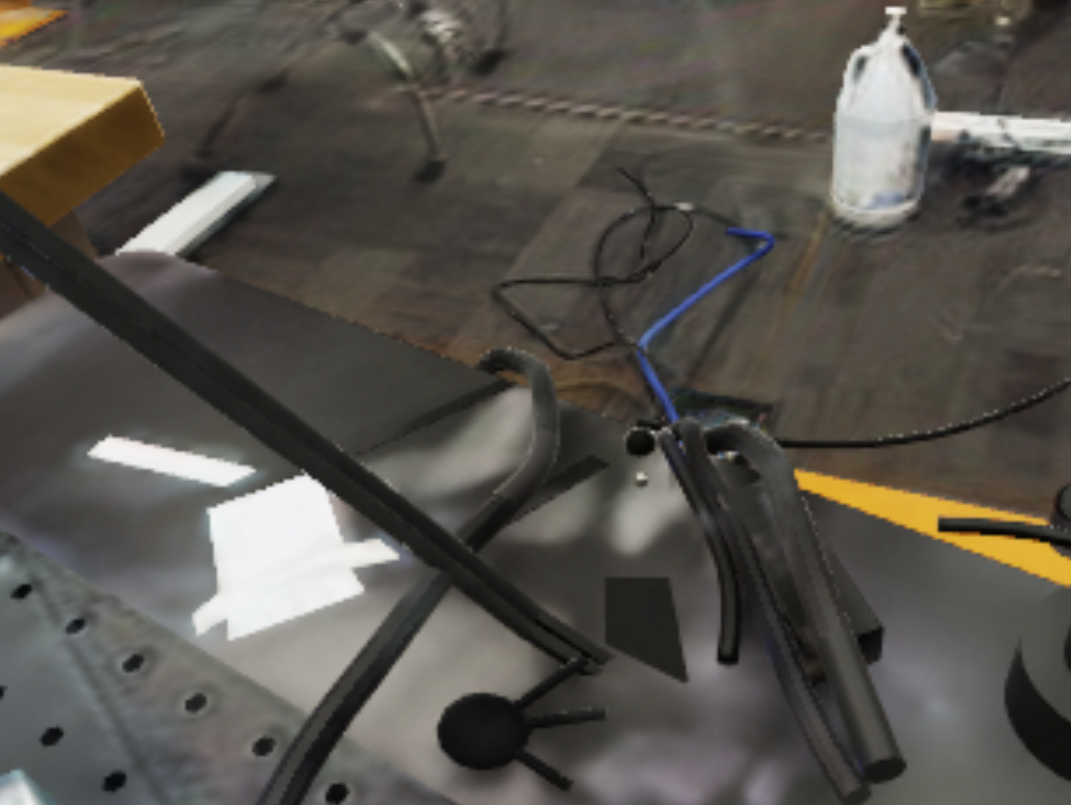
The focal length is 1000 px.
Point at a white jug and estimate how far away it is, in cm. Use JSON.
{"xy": [890, 124], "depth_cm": 167.6}
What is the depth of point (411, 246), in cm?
184.5
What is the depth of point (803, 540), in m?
0.265
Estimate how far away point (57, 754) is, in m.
0.252
